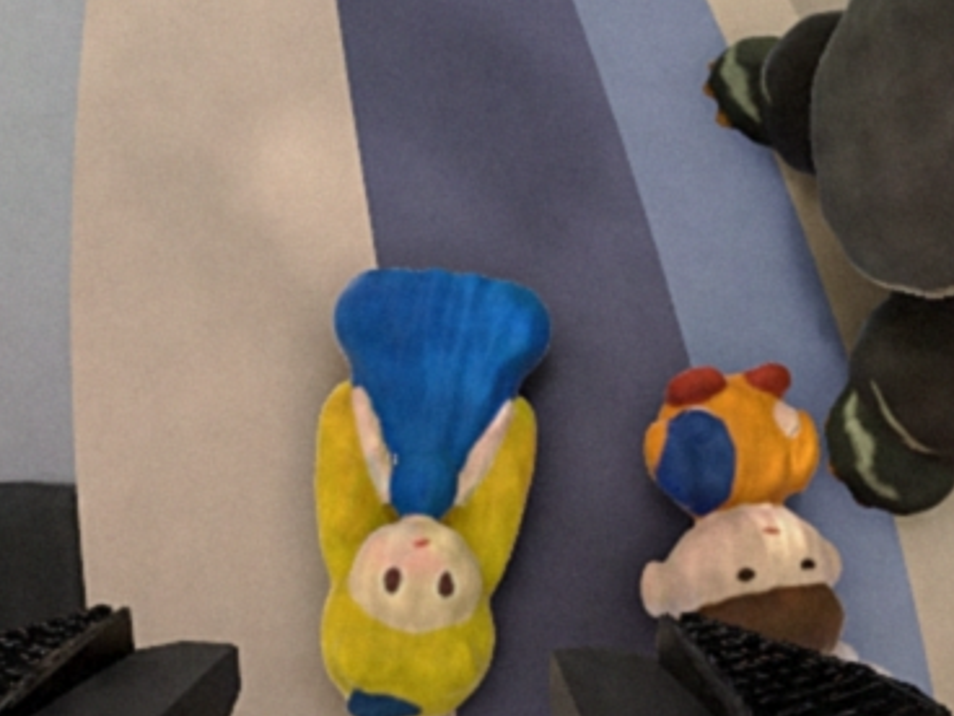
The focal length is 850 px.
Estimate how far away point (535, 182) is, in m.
0.226
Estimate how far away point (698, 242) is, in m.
0.225
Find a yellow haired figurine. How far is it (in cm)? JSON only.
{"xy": [416, 540], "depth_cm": 16.6}
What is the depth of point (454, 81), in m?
0.235
